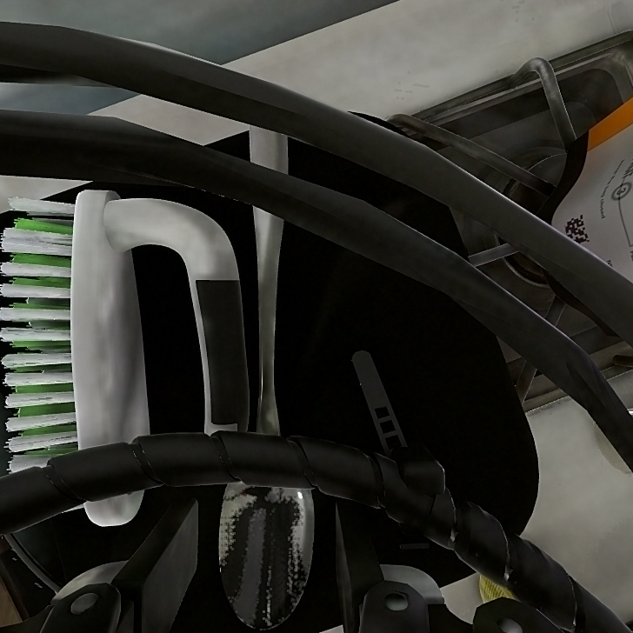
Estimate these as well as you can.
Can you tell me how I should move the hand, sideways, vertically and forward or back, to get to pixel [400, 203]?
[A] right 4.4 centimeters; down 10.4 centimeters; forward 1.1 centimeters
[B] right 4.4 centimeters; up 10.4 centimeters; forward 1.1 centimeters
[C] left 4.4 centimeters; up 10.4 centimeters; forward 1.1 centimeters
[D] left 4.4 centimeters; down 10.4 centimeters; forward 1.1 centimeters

B

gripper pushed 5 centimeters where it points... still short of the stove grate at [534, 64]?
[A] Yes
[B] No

A

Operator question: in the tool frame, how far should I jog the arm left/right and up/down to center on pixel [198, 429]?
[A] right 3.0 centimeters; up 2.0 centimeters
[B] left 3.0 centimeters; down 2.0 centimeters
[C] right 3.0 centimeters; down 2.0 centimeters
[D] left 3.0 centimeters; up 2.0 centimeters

D

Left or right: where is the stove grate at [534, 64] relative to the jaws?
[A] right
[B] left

A

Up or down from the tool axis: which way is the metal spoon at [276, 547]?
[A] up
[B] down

B

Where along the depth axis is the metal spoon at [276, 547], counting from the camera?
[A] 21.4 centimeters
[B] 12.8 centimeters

B

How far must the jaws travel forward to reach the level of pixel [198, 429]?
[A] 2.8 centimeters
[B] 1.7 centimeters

A

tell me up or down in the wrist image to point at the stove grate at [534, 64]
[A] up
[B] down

A

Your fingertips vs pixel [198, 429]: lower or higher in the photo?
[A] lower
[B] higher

A

